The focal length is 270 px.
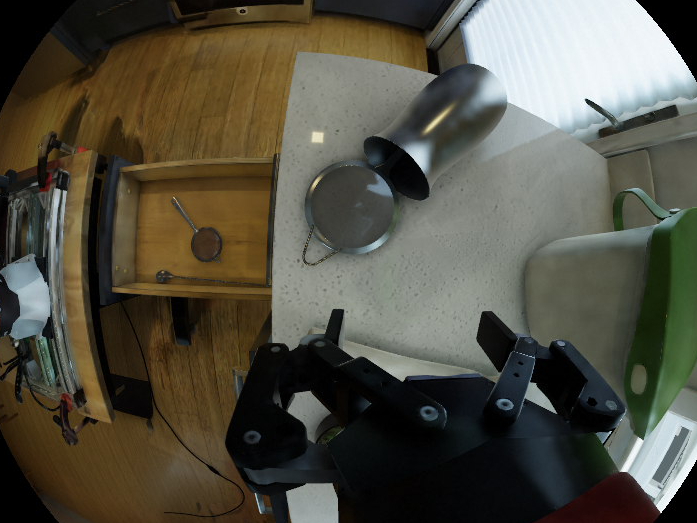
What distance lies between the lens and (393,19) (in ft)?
3.52

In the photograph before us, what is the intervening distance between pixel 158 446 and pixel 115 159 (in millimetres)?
1592

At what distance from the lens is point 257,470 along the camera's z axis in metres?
0.06

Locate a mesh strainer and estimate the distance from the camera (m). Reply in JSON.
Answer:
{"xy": [344, 199], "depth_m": 0.210}

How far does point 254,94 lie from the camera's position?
43.05 inches

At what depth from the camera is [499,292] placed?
0.30 metres

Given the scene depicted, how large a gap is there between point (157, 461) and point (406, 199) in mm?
1957

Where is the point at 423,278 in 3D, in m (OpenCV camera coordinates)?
(0.082, 0.018, 0.284)

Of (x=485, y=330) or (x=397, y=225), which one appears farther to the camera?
(x=397, y=225)

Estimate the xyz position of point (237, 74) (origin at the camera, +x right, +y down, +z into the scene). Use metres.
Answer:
(-0.575, -0.965, 1.071)

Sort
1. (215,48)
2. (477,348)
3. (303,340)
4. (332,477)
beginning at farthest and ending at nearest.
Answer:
(215,48)
(477,348)
(303,340)
(332,477)

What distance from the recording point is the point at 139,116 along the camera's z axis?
0.98 m

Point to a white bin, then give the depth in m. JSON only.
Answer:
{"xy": [652, 280], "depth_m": 0.108}

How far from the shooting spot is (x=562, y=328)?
0.781 feet

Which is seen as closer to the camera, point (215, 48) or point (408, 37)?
point (215, 48)

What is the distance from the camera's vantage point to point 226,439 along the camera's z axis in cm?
5.7

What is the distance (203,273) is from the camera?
53.0cm

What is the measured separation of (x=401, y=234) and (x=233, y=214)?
1.329 ft

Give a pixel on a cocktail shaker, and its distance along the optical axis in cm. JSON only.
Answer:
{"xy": [460, 127], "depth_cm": 20.4}

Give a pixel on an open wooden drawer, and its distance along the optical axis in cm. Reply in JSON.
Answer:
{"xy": [125, 265], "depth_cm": 45.3}

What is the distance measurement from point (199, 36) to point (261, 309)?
5.298 ft
